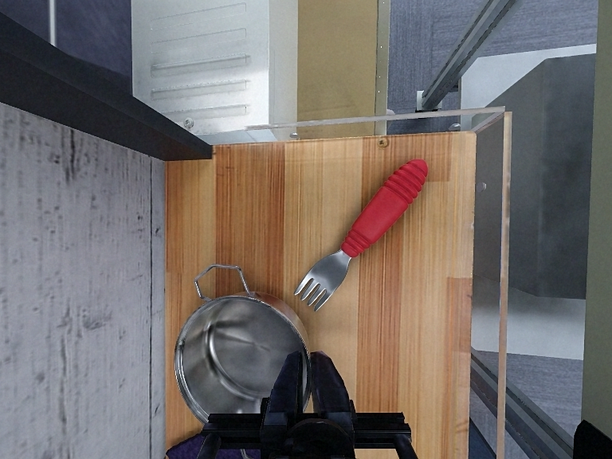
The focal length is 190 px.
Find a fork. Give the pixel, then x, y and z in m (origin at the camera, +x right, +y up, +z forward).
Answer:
(392,199), at (0.059, 0.020, 0.131)

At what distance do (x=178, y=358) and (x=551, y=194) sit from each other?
49.6 centimetres

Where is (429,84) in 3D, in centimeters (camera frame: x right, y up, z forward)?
(32.0, 37.4, 49.9)

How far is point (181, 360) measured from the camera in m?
0.145

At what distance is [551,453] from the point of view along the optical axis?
0.213m

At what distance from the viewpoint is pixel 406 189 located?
13.1cm

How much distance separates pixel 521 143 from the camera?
31.4 centimetres

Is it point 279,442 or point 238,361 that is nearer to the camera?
point 279,442

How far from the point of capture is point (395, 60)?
2.076 feet

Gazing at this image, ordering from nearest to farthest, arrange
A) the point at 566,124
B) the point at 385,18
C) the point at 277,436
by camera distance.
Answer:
the point at 277,436, the point at 385,18, the point at 566,124

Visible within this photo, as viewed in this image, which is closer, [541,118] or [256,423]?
[256,423]

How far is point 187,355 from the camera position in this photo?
0.150 meters

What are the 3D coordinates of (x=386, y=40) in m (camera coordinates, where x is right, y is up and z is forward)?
(0.091, 0.213, 0.217)

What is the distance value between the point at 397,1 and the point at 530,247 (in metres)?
0.837

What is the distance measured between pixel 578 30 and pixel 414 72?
0.441 m

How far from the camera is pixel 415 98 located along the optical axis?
626 mm

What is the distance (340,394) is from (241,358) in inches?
4.03

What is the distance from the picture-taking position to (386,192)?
0.132 metres
